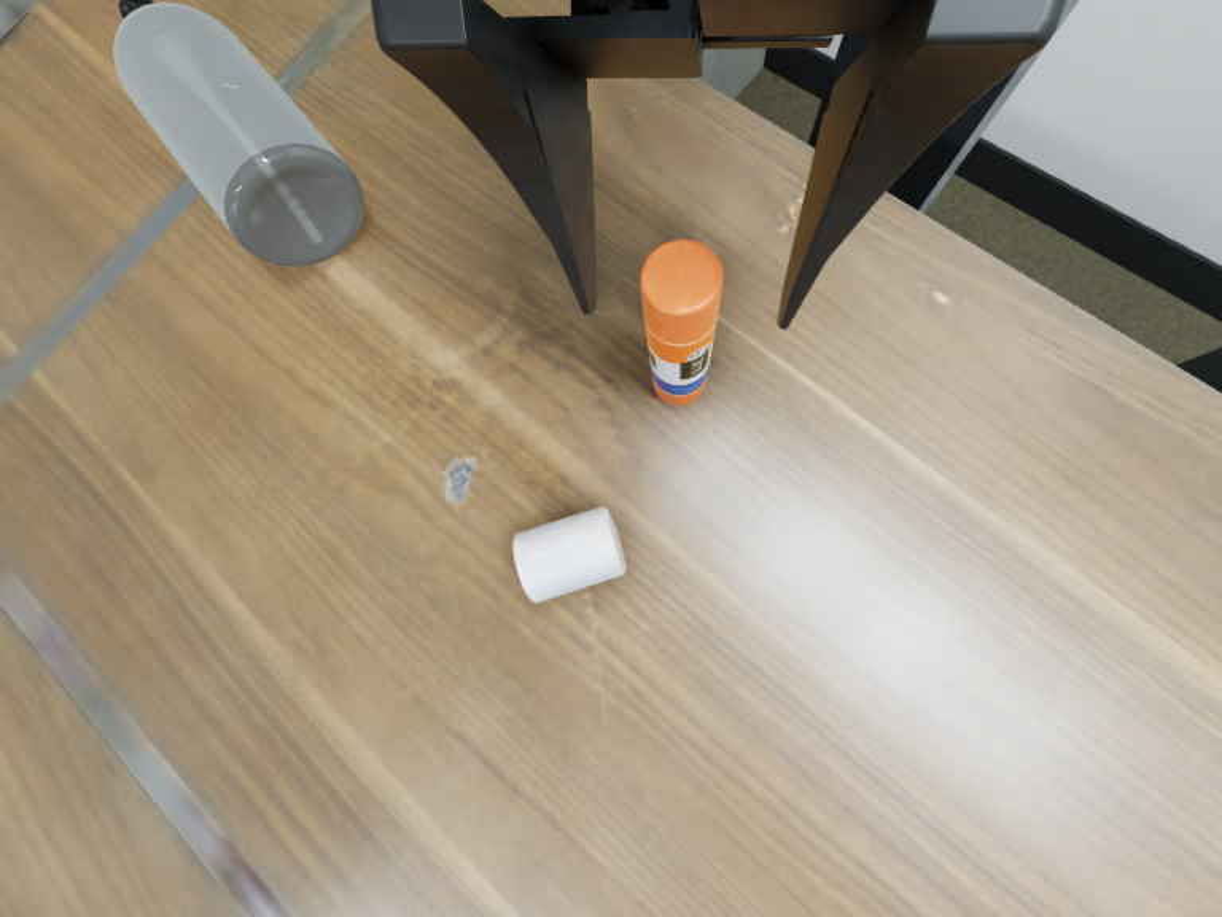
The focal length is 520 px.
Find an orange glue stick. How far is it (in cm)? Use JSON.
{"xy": [673, 366], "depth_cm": 21.4}
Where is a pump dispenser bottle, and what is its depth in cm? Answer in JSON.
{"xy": [317, 212], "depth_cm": 28.3}
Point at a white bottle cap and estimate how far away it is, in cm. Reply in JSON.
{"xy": [578, 564], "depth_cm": 22.8}
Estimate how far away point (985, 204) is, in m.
1.156
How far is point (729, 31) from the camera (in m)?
0.127
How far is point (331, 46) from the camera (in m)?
0.341
